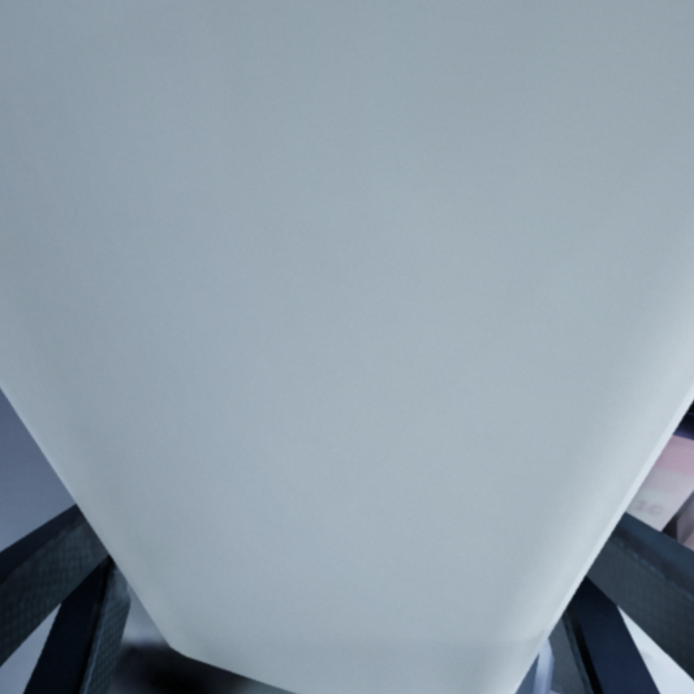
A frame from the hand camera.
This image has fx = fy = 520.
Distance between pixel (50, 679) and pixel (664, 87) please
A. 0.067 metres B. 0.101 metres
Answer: B.
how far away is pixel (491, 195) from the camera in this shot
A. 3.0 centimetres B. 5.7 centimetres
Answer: A.
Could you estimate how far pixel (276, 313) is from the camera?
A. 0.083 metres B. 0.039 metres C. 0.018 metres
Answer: B.
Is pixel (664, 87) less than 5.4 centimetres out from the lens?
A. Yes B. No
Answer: A.
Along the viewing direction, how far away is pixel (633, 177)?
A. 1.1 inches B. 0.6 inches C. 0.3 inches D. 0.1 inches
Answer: A.
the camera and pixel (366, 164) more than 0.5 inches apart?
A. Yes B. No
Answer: A.
